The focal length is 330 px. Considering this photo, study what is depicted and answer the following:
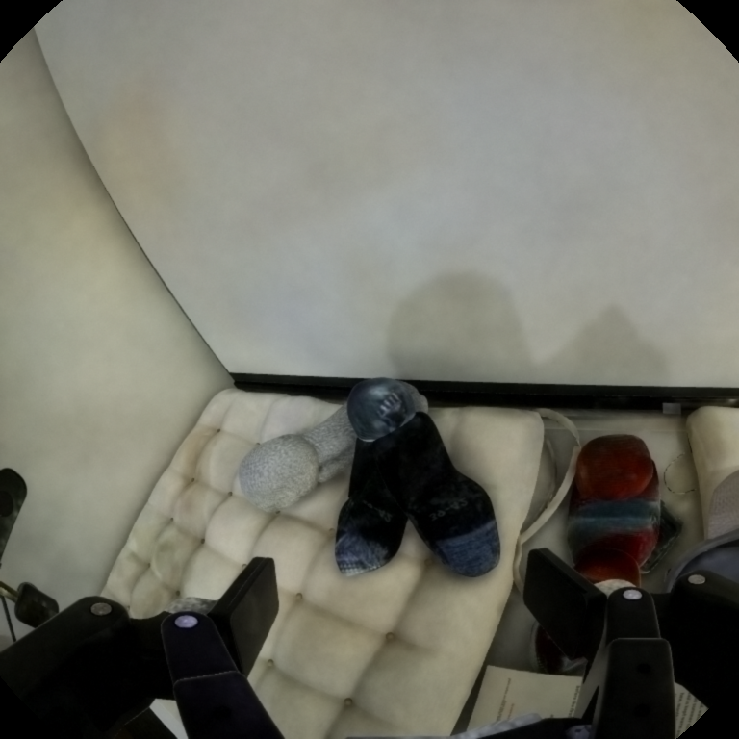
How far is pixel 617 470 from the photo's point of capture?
0.203m

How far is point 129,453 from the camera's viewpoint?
0.336m

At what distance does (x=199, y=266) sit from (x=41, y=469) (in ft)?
0.982

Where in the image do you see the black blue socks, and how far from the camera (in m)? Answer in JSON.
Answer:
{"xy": [447, 503], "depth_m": 0.205}

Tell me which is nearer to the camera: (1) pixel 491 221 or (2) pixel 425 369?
(1) pixel 491 221

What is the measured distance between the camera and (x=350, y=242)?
23.2 cm

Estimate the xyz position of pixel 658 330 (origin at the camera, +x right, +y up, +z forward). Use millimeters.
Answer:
(213, 29, 177)

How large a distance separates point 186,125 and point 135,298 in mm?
242

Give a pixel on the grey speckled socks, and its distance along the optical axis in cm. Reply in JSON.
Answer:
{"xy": [323, 451], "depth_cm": 26.8}

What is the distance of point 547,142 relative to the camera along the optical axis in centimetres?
13.2

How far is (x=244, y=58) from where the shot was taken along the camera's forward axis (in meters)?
0.138

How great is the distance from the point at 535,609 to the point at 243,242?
313mm

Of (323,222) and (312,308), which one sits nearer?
(323,222)

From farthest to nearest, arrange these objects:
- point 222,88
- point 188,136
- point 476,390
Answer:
1. point 476,390
2. point 188,136
3. point 222,88

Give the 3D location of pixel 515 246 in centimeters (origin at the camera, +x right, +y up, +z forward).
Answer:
(9.3, 7.8, 18.8)

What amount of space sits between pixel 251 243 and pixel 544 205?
23.1cm

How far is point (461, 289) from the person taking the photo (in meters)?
0.228

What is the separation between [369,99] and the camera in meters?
0.148

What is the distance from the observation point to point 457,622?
6.35 inches
